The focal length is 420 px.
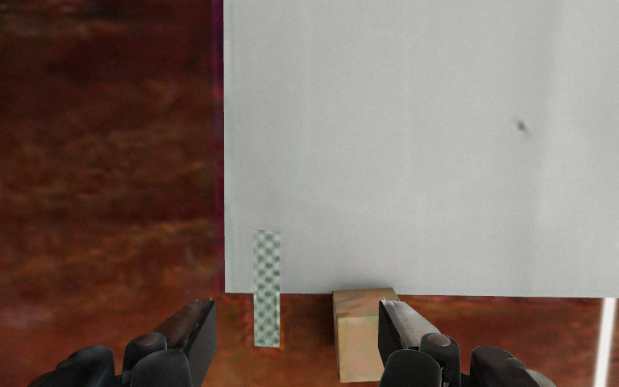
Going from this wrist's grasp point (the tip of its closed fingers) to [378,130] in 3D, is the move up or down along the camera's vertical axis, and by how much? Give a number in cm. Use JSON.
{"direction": "up", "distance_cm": 7.4}

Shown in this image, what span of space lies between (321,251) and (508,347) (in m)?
0.107

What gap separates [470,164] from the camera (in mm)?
194

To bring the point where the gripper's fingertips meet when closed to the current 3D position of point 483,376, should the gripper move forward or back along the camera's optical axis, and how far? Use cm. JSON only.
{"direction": "back", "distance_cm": 6.1}

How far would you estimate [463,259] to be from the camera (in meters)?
0.202

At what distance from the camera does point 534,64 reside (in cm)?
18.7

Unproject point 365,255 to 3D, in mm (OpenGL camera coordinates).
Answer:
(27, -30, -201)

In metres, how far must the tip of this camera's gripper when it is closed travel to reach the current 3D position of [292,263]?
0.046

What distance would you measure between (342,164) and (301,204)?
0.027 meters

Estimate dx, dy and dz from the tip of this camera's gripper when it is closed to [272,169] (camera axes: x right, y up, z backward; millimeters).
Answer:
(-13, 56, -37)

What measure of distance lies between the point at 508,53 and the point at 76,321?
0.787 feet

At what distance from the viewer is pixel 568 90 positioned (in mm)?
189

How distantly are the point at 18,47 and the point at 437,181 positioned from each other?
0.649 ft

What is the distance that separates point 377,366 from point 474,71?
0.447 feet

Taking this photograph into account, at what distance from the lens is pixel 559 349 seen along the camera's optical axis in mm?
210

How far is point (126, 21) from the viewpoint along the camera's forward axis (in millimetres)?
183

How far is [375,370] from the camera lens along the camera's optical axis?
178 mm

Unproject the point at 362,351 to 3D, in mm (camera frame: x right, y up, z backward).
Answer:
(22, -67, -177)

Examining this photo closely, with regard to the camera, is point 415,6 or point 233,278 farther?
point 233,278

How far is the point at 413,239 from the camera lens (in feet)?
0.656

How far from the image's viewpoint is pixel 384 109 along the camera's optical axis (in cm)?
19.0

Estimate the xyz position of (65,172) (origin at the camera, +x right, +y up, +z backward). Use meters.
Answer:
(-0.113, 0.010, -0.194)

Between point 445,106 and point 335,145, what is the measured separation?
0.173ft
